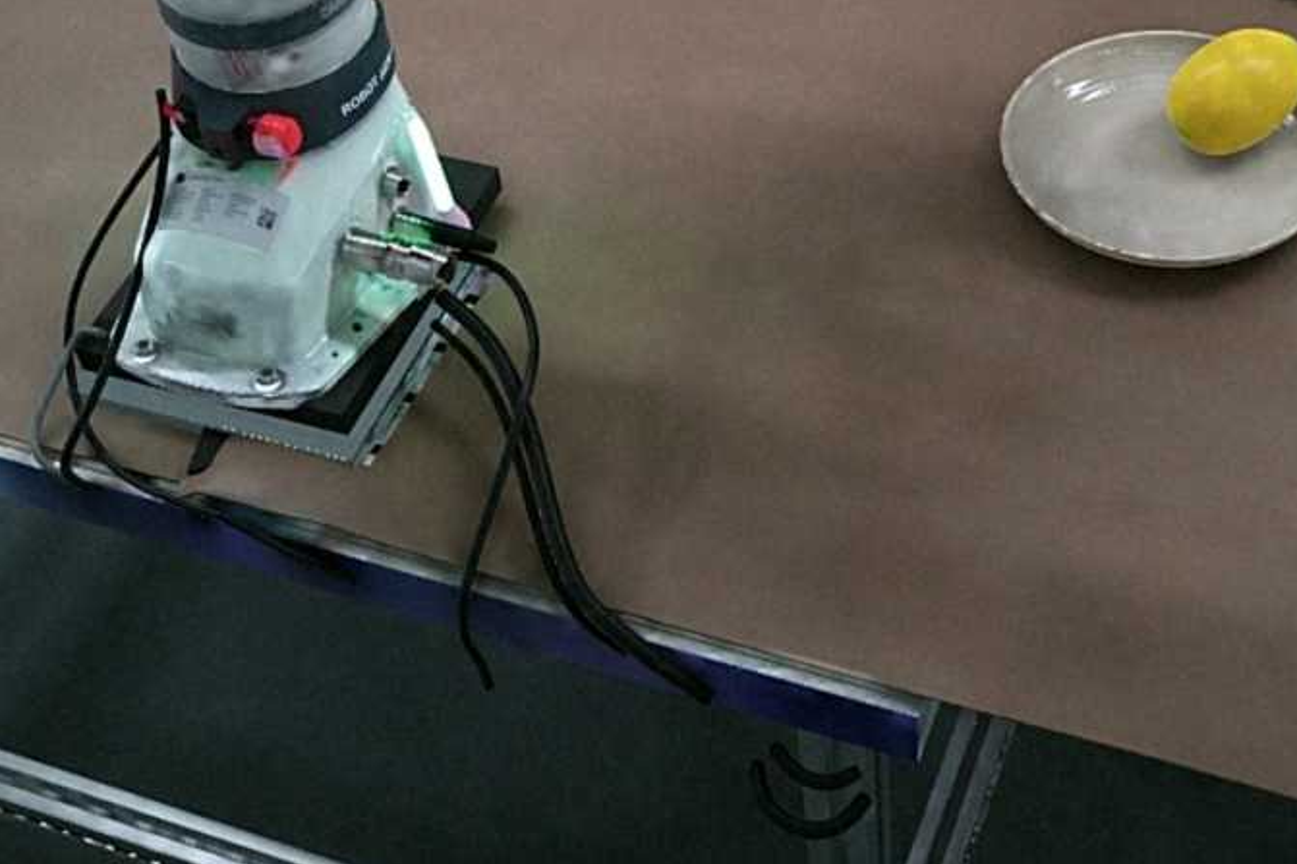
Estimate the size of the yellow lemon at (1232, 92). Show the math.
Physical span ≈ 8.7 cm
Opposite edges: (1184, 141), (1289, 36)
Apparent span = sqrt((1289 - 1184)^2 + (141 - 36)^2) = 148 px
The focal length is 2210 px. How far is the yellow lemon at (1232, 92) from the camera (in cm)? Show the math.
Depth = focal length * physical span / apparent span = 2210 * 8.7 / 148 = 129.9 cm
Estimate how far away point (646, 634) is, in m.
1.124
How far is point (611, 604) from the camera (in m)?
1.129
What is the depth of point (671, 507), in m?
1.170
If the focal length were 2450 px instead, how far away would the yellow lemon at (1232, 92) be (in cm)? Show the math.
Depth = focal length * physical span / apparent span = 2450 * 8.7 / 148 = 144.0 cm
